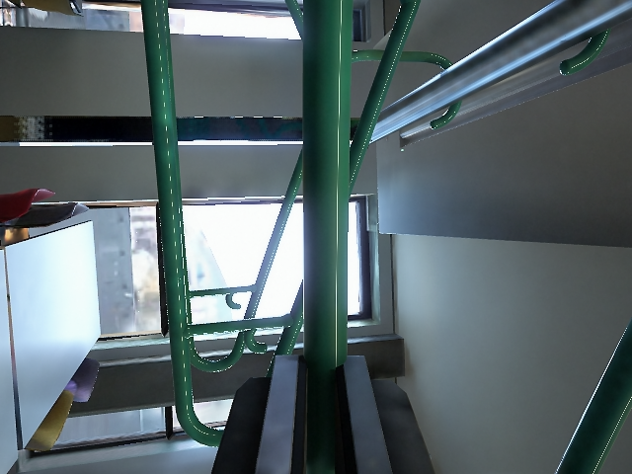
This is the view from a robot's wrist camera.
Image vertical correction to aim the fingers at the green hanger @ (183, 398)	down
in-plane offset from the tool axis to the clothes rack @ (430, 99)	right: 0.087m; up: 0.056m
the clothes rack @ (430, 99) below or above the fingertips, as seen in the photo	above
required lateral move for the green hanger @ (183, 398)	left
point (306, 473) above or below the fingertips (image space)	below
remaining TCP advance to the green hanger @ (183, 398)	0.118m
